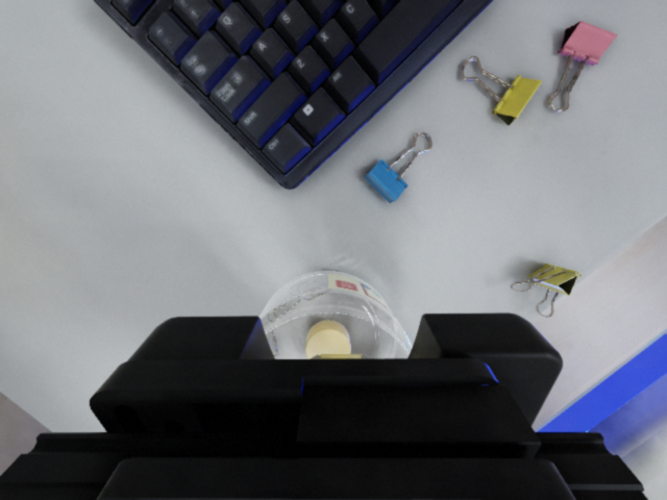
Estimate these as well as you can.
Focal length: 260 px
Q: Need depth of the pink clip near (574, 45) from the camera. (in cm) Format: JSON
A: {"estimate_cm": 16.7}
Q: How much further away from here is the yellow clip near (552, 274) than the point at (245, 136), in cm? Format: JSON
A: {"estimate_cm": 2.8}
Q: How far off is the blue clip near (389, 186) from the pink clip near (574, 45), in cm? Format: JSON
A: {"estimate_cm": 14.6}
